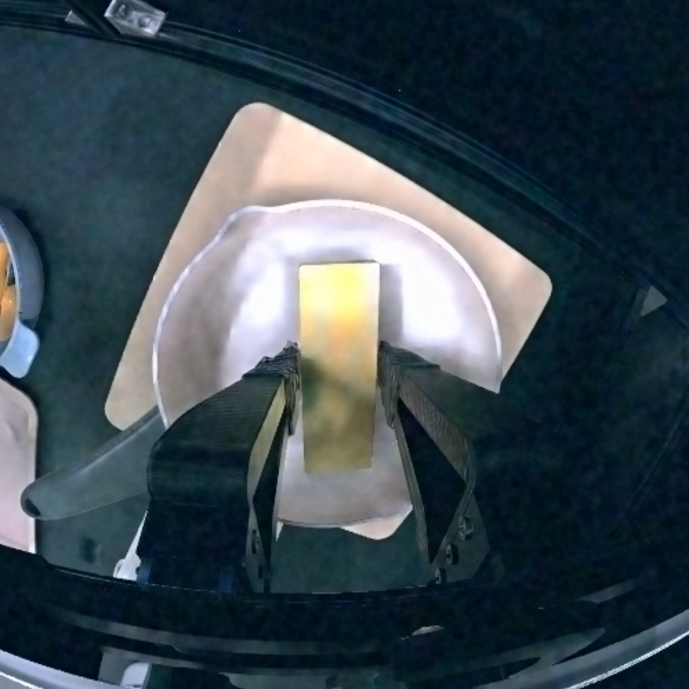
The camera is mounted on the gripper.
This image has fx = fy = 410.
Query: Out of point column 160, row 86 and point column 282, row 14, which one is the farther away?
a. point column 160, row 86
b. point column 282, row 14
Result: a
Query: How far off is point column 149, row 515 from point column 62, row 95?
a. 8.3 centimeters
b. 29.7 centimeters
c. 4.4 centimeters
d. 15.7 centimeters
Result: b
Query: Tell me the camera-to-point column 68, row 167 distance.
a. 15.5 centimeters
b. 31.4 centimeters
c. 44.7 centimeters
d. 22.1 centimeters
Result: d
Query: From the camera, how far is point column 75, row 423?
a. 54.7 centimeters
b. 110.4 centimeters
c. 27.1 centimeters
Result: c
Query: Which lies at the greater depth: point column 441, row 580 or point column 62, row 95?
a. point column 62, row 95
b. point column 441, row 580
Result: a
